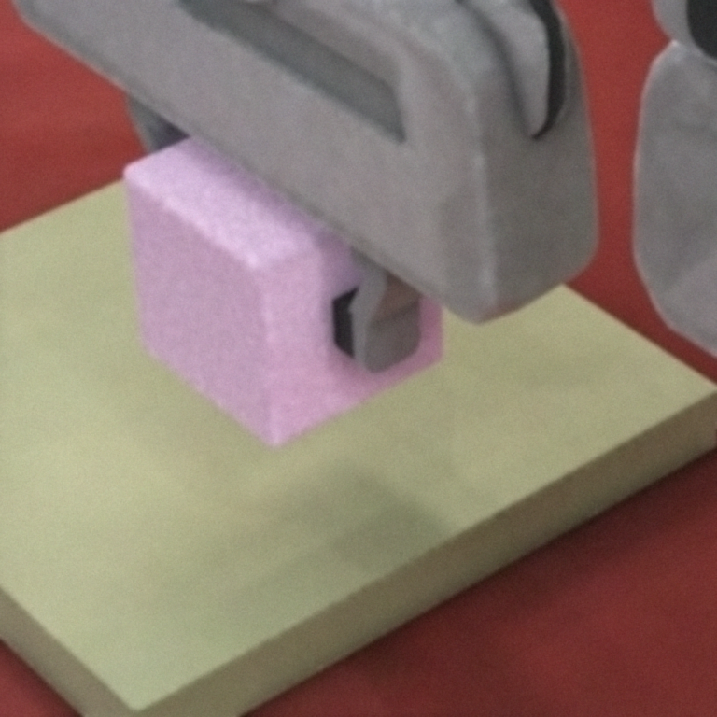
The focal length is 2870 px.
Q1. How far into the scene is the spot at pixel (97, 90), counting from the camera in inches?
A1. 38.9

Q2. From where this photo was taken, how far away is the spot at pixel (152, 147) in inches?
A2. 29.9

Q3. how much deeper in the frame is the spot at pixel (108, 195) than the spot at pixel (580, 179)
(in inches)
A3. 9.9

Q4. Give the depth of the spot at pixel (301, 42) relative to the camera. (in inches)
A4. 26.3

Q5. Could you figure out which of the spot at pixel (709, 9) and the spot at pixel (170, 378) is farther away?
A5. spot at pixel (170, 378)

